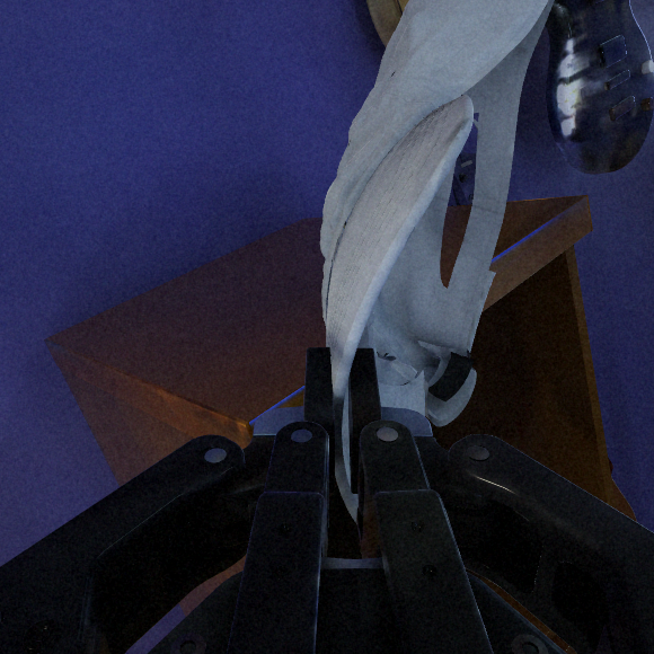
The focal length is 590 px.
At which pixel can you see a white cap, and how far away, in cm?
(392,295), 33.4 cm

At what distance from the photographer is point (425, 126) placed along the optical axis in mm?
188

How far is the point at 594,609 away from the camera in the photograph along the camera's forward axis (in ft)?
0.37

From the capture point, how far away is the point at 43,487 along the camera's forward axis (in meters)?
0.65

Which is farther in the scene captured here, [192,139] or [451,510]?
[192,139]

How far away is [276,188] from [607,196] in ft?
3.12

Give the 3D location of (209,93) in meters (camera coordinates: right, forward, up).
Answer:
(-0.147, 0.737, 0.293)

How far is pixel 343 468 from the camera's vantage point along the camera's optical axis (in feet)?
0.52

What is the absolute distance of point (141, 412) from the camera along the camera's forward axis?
0.46 meters

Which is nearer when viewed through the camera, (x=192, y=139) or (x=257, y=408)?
(x=257, y=408)

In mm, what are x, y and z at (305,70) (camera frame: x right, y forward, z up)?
(-31, 826, 359)

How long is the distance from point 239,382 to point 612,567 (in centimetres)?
28.0

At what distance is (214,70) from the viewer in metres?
0.74

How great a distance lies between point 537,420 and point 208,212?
464 millimetres

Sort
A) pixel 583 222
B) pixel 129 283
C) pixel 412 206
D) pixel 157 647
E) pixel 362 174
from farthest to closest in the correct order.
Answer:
pixel 129 283
pixel 583 222
pixel 362 174
pixel 412 206
pixel 157 647

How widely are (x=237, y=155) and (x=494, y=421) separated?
464mm

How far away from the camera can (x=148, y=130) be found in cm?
69.2

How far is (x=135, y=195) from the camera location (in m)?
0.69
